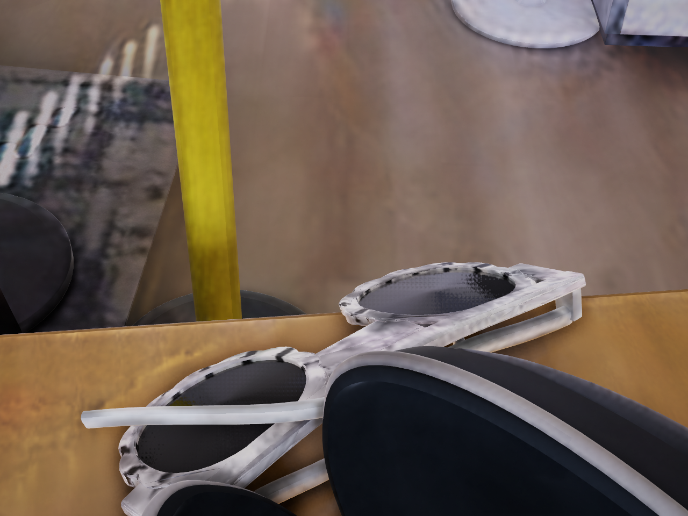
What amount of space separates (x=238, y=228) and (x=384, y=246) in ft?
0.832

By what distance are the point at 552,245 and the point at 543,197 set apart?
12.7 centimetres

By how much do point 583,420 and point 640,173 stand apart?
1.764 m

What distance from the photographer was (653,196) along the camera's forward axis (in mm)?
1752

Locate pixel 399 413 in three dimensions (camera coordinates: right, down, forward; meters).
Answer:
(0.010, 0.029, 0.179)

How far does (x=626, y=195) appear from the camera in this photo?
1753mm

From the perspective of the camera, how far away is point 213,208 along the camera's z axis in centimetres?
115.8

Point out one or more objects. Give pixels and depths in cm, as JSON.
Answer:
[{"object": "white sunglasses", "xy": [233, 430], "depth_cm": 18.9}]

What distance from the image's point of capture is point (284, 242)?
64.38 inches

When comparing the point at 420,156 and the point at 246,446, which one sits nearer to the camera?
the point at 246,446

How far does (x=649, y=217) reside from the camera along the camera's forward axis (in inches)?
67.31

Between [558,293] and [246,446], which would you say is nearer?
[246,446]

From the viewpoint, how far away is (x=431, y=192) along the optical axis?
68.65 inches

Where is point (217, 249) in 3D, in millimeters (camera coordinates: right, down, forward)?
(-158, -10, 1201)

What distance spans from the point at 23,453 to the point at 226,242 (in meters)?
0.998

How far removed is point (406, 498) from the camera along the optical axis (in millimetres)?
184

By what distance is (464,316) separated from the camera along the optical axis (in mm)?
205

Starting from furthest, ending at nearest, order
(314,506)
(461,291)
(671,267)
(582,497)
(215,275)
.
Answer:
(671,267), (215,275), (461,291), (314,506), (582,497)
